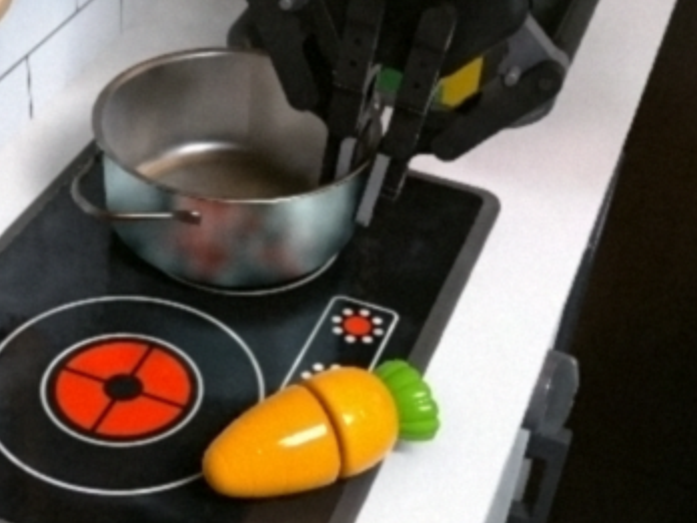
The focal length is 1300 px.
Question: Checking: how far is the point at [695, 317] from my camera right now? Tell me briefly.
Answer: Roughly 145.4 cm.

Question: I'd like the distance from the camera to the toy carrot located at [281, 461]. Tell me briefly.
Answer: The toy carrot located at [281, 461] sits about 42.9 cm away.

Question: How far do you reckon the toy carrot located at [281, 461] is from the point at [315, 231]? Tell me briefly.
Answer: I'd say 12.1 cm.

